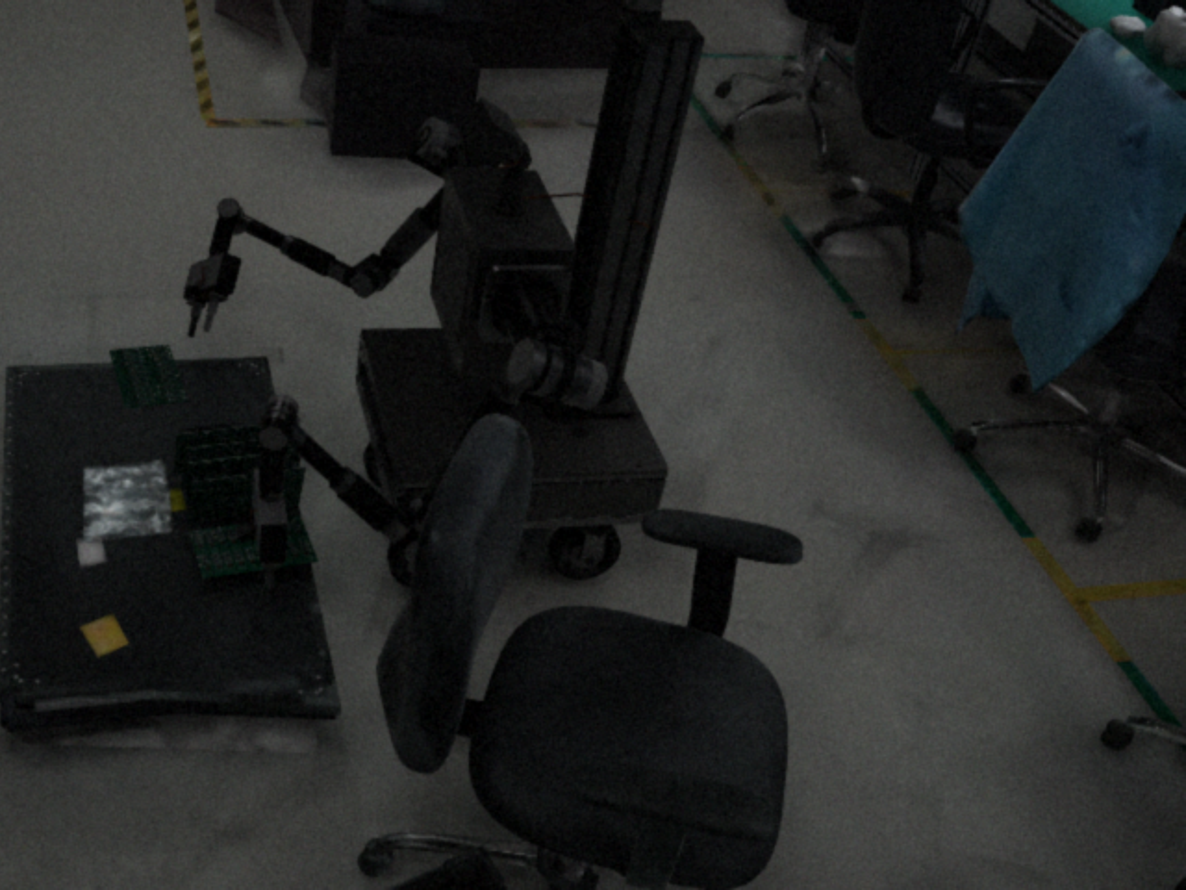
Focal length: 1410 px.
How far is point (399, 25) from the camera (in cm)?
443.7
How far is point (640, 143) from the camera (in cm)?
249.1
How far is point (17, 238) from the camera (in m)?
3.809
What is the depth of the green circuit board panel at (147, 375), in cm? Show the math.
True size ~ 13.3 cm
Edge pixels: (116, 379), (177, 372)
Size in pixels = sqrt((177 - 116)**2 + (379 - 372)**2) = 61 px
Distance = focal length * true size / size in pixels = 1410 * 13.3 / 61 = 307.4 cm
